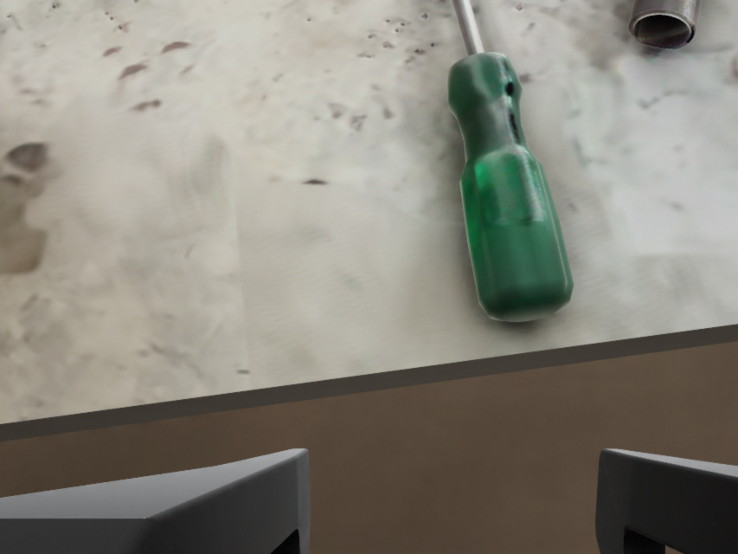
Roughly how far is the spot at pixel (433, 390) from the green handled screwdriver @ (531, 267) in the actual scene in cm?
79.3
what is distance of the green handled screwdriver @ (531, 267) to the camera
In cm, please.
23.4
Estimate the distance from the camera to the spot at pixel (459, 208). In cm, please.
26.8
